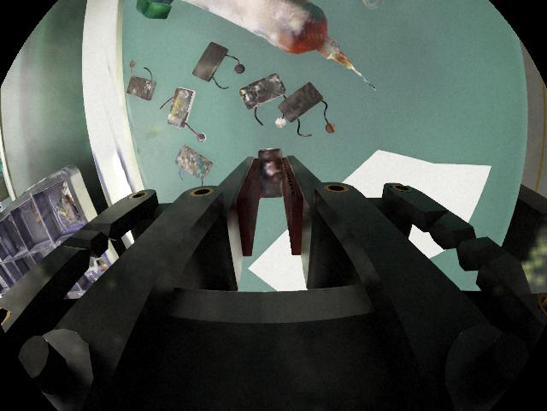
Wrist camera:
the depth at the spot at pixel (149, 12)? around 0.087 metres
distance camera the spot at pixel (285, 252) around 0.183 metres
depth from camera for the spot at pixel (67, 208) around 0.134 metres
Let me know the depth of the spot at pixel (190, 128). around 0.144 metres
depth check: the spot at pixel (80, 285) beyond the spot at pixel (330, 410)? yes
